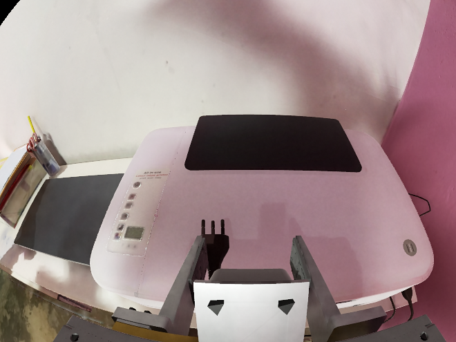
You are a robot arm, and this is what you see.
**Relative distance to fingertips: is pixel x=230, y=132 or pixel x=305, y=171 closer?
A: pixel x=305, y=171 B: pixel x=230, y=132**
A

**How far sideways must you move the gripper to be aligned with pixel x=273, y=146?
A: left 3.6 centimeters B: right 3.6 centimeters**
B

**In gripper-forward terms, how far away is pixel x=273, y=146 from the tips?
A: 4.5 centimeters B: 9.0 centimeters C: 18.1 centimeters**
C

